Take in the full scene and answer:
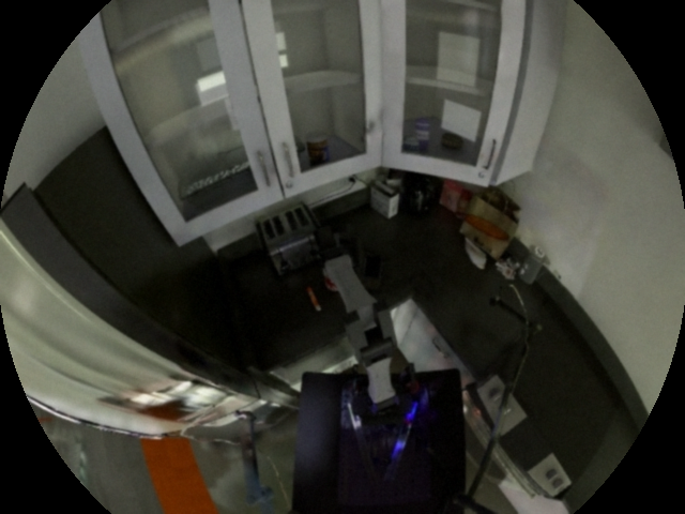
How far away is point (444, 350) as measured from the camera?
95.1 cm

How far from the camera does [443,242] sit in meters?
1.15

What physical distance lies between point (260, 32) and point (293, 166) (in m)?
0.39

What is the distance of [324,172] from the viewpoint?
70.9 centimetres

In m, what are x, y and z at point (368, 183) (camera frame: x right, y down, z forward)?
(0.149, -0.417, 1.306)

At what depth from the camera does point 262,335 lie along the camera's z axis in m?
0.91

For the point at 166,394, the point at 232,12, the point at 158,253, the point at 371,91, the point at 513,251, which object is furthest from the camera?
the point at 513,251

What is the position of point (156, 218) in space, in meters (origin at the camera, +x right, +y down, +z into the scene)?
(-0.535, -0.110, 0.535)

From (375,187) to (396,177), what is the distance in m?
0.16

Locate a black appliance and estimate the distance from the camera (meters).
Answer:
(415, 185), 1.159 meters

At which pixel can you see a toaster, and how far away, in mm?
(279, 237), 990 mm

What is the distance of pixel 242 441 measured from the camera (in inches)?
14.35

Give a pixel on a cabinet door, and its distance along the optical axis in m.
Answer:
[474,108], 0.530 m

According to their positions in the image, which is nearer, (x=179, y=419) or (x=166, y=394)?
(x=166, y=394)

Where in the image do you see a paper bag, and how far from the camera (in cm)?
(489,209), 88.4 cm

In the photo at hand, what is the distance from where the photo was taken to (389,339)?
462 mm

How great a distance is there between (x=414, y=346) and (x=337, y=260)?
3.123 feet

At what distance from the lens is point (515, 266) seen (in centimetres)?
98.9

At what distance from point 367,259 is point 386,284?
139mm

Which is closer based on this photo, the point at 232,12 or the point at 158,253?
the point at 232,12

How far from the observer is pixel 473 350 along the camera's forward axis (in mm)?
793
